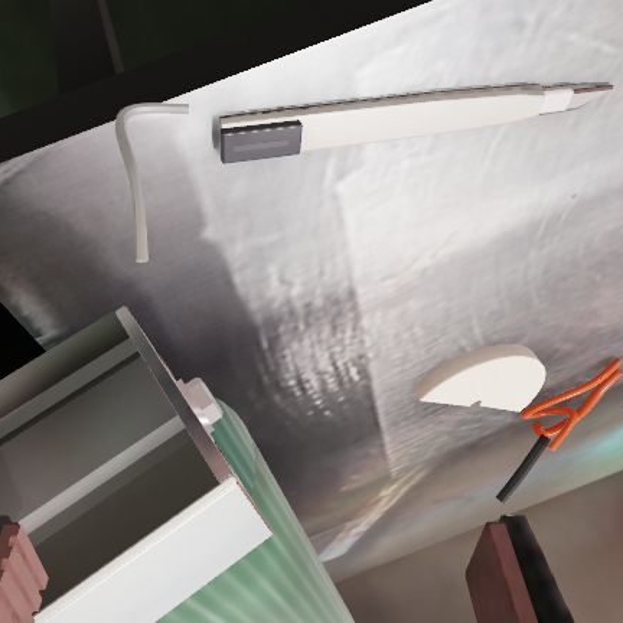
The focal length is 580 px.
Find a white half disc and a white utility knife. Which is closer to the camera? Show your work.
White half disc: at (512, 378), depth ≈ 37.1 cm
White utility knife: at (443, 117), depth ≈ 21.3 cm
Comparison: 21.3 < 37.1
Closer to the camera: white utility knife
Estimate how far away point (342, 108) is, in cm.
20.0
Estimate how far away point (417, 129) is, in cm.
21.4
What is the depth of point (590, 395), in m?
0.437
